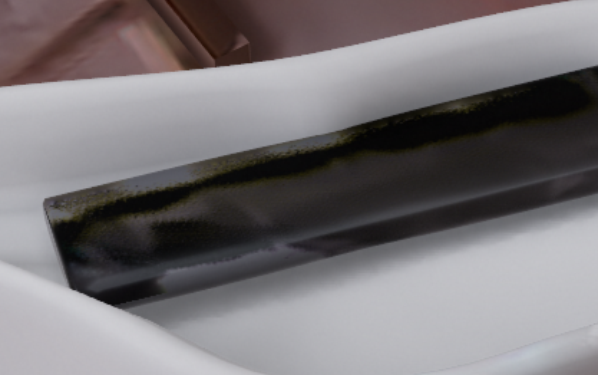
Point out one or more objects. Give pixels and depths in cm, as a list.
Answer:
- long black packet [155,211]: 317.2 cm

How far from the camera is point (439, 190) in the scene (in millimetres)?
3173

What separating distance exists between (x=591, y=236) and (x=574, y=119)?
0.220 feet

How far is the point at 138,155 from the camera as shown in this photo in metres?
3.211

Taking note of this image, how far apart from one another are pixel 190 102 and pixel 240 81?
30mm

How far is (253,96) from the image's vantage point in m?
3.194

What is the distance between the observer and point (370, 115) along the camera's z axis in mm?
3216

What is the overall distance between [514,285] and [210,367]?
202mm

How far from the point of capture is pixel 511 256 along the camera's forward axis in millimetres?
3183

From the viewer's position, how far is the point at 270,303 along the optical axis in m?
3.176

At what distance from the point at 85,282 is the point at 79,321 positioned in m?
0.057

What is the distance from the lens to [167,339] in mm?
3073

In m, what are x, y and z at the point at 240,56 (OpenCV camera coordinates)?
(-0.036, -0.080, 3.517)

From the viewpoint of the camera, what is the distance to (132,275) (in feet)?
10.313

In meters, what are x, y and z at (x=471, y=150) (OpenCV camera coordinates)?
(0.096, -0.021, 3.191)
